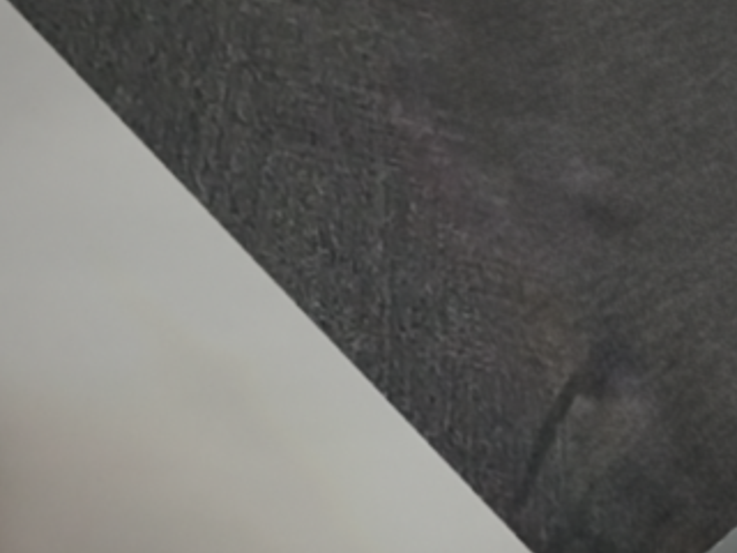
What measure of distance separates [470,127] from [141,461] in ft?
4.33

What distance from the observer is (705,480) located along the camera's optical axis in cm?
154.7

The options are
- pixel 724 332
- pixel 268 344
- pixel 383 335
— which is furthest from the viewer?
pixel 724 332

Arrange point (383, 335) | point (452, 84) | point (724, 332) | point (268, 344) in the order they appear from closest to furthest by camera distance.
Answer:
point (268, 344) < point (383, 335) < point (724, 332) < point (452, 84)

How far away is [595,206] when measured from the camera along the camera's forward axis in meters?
1.78

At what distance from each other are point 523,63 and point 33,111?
54.16 inches

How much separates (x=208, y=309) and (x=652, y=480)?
1.06m

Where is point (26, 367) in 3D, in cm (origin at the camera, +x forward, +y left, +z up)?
(53.6, 13.6, -3.6)

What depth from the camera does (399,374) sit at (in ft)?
4.94

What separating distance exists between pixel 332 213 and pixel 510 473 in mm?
401

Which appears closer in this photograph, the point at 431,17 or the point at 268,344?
the point at 268,344

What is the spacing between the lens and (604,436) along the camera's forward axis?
1541 mm

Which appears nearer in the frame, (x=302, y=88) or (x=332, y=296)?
(x=332, y=296)

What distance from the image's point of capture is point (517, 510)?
56.81 inches

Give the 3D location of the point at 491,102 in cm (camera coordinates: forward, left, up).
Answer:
(183.7, -17.8, 25.1)

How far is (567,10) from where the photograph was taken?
2024mm

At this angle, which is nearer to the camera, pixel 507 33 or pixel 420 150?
pixel 420 150

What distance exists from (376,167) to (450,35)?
1.033 feet

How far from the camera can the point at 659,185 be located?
1.84 meters

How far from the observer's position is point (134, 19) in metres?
1.72

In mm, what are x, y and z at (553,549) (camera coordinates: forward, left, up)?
(1426, -208, -308)

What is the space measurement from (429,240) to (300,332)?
3.501 feet

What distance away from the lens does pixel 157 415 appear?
540mm
